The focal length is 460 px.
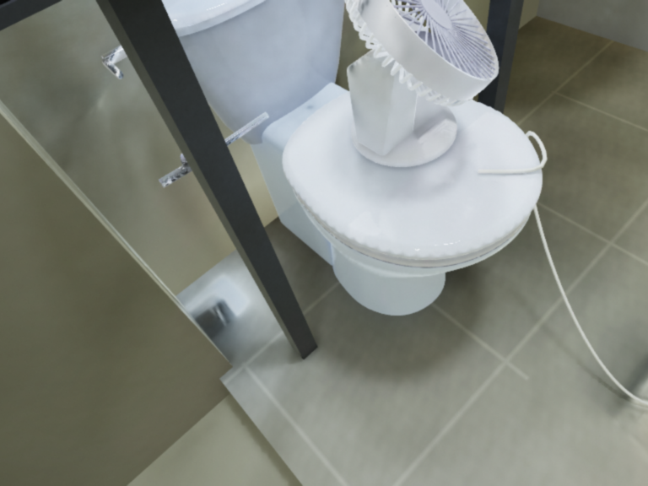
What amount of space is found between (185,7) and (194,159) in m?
0.267

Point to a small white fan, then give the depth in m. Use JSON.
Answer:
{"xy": [398, 110], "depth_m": 0.647}

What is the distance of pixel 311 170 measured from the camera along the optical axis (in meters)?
0.752

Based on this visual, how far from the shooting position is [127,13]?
397mm

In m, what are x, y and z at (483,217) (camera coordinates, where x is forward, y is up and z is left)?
(0.642, 0.037, -0.225)

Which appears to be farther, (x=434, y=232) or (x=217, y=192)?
(x=434, y=232)

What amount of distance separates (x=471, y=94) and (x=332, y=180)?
257 mm

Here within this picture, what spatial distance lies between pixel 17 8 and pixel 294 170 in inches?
18.26

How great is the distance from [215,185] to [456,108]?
0.450 metres

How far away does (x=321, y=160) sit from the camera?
0.763 meters

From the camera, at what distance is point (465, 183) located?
0.683 m

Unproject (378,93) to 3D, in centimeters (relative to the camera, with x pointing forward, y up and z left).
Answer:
(62.2, 20.4, -7.4)

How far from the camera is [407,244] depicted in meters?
0.638

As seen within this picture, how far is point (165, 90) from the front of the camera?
45.8cm

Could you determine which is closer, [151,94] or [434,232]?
[151,94]

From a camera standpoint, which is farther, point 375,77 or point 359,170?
point 359,170

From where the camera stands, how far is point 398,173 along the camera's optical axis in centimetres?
71.7

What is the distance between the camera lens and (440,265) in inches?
25.82
